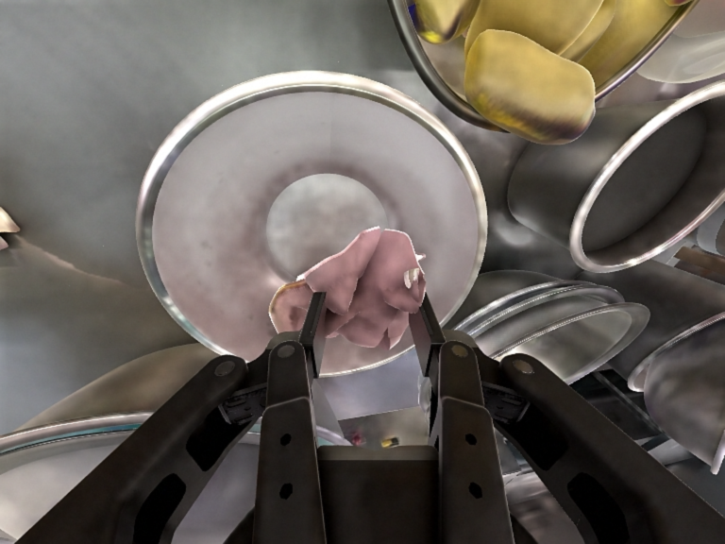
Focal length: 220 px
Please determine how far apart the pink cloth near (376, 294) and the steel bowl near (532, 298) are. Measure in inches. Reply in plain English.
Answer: From the pink cloth near (376, 294) to the steel bowl near (532, 298) it is 5.6 in.
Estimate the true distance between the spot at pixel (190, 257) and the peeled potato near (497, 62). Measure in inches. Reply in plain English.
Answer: The spot at pixel (190, 257) and the peeled potato near (497, 62) are 8.2 in apart.
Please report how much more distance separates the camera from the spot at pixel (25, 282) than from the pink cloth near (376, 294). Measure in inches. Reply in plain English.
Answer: Along the depth axis, the spot at pixel (25, 282) lies beyond the pink cloth near (376, 294) by 2.9 in.
